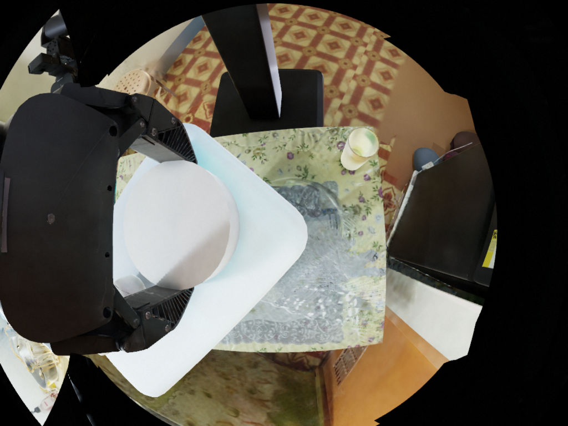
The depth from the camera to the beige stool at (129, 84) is 951mm.
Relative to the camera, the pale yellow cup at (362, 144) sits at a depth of 493mm.
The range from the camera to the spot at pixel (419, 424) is 9mm.
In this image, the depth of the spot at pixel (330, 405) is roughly 798mm.
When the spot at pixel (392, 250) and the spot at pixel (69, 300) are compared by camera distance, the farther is the spot at pixel (392, 250).
